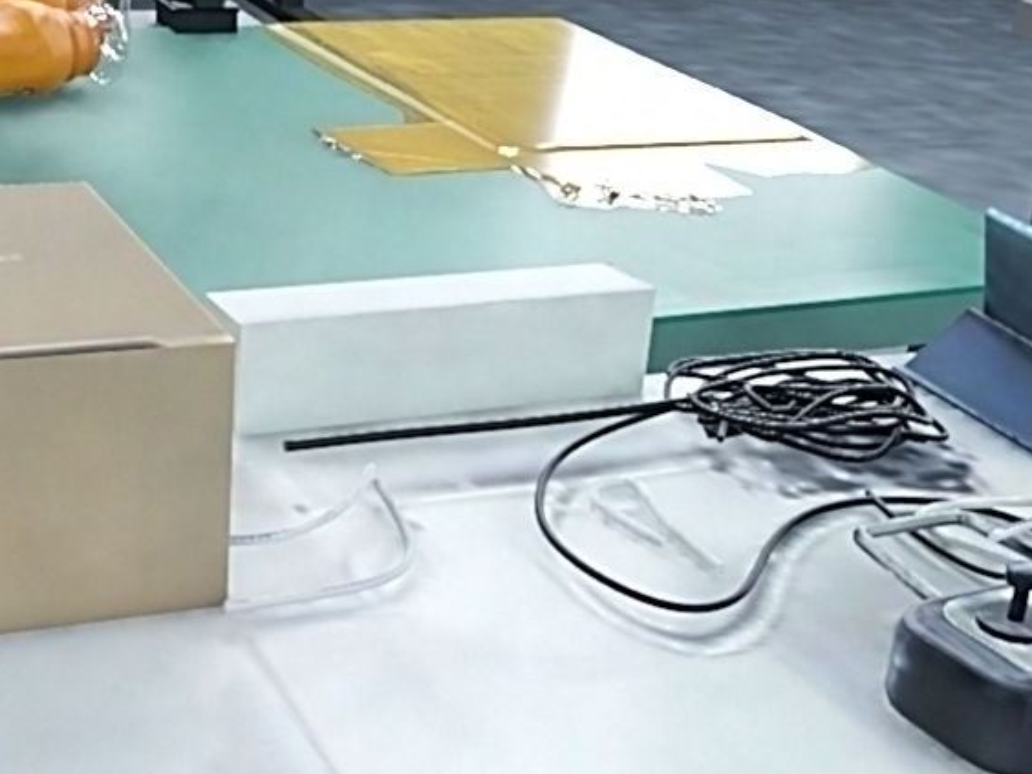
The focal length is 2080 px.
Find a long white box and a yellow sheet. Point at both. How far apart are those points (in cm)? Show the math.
Long white box: pixel (527, 346), depth ≈ 119.3 cm
Yellow sheet: pixel (599, 116), depth ≈ 174.4 cm
Difference in the image plane ≈ 29.0 cm
Depth difference = 174.4 − 119.3 = 55.1 cm
Total distance = √(difference in the image plane² + depth difference²) = √(29.0² + 55.1²) = 62.3 cm
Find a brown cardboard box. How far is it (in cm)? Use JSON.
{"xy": [52, 388], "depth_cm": 87.0}
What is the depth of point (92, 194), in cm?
106.1
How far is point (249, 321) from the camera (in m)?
1.106
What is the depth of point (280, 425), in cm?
114.2
